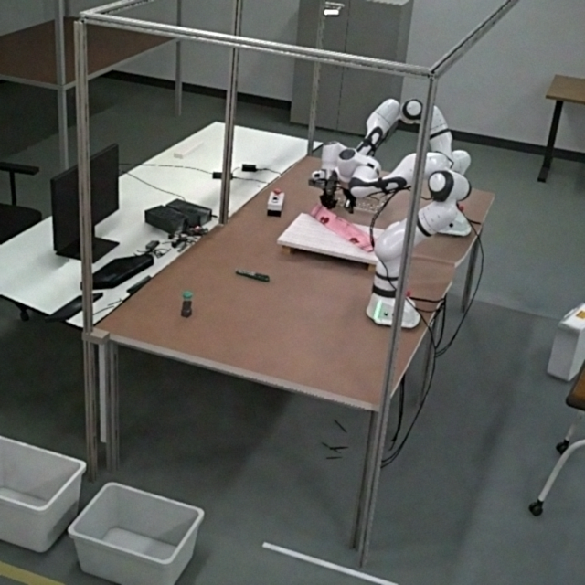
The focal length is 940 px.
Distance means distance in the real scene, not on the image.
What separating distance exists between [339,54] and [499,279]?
3467 mm

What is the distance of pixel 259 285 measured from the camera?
4123 millimetres

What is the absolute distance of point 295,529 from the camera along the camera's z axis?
3825 mm

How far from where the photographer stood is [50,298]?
3886 millimetres

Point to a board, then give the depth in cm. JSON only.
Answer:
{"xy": [317, 235], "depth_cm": 447.0}

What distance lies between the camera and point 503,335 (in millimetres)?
5393

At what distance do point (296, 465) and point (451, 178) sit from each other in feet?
4.862

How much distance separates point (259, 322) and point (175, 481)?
807 millimetres

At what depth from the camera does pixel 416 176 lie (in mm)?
2924

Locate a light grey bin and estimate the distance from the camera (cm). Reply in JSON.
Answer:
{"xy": [146, 533], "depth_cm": 370.7}

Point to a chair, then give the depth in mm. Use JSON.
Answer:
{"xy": [563, 449], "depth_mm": 4395}

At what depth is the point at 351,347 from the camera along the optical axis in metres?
3.711

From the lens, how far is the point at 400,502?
158.55 inches

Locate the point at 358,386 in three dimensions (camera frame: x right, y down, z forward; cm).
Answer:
(24.5, 34.6, 346.9)

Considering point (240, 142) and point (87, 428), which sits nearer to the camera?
point (87, 428)

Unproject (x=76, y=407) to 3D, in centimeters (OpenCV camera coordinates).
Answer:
(-102.6, 54.4, 446.0)

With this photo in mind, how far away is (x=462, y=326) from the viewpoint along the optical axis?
5.453m

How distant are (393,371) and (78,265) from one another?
64.70 inches

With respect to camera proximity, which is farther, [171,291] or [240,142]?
[240,142]

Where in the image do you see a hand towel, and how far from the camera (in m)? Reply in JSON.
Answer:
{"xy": [348, 234], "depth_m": 4.469}
